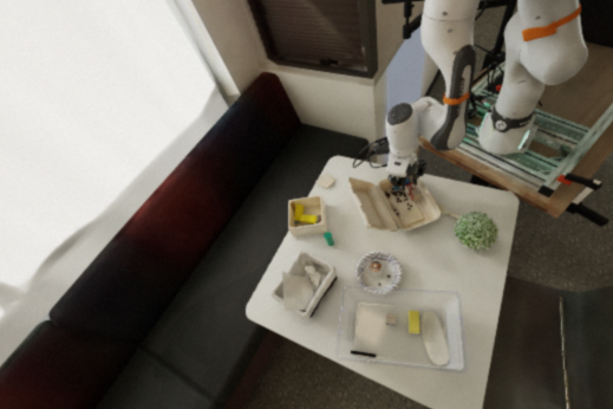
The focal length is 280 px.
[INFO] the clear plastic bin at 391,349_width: 19.9cm
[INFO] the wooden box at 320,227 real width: 14.7cm
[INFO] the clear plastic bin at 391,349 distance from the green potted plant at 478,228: 44.2cm
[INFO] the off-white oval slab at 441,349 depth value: 79.1cm
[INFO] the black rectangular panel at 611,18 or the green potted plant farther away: the black rectangular panel
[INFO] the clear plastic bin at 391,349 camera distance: 81.9cm
